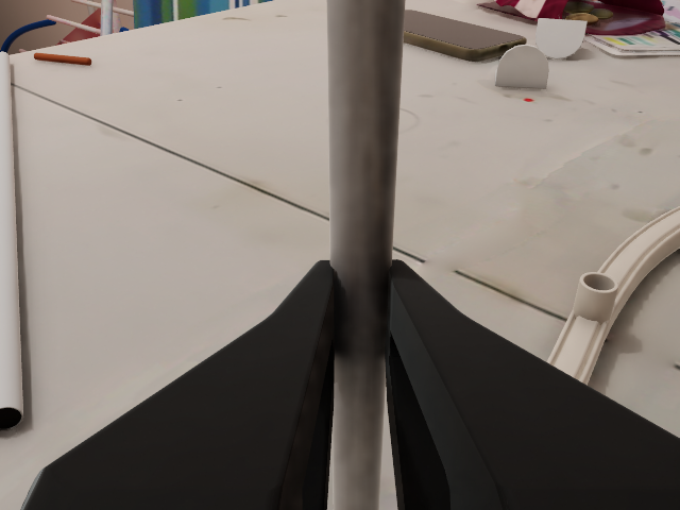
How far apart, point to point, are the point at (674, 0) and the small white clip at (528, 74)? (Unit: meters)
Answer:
It's about 0.428 m.
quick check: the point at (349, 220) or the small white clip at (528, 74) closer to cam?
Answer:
The nearer one is the point at (349, 220).
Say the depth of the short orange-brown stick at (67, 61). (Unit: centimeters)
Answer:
Roughly 60.9 cm from the viewpoint.
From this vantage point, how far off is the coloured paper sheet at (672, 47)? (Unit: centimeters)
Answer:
The depth is 62.5 cm.
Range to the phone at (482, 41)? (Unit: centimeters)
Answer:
Close to 61.8 cm.
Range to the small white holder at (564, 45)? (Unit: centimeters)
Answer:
Roughly 60.4 cm.
